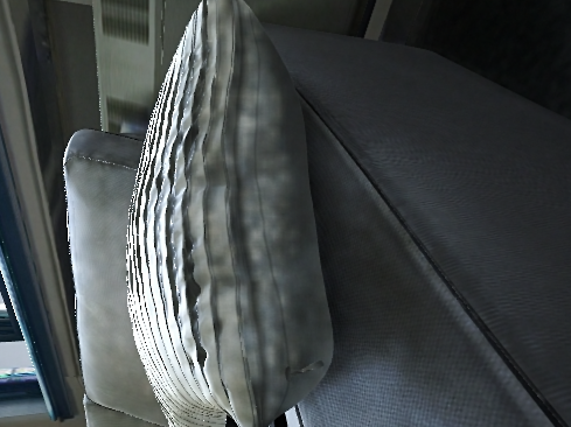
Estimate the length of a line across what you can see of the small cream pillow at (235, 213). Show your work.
Real span ≈ 14.0 cm
Edges: (127, 228), (312, 203)
Span in pixels = √((312 − 127)² + (228 − 203)²) = 187 px
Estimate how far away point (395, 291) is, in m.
0.219
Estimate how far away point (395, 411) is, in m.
0.211
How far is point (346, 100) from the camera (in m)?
0.370
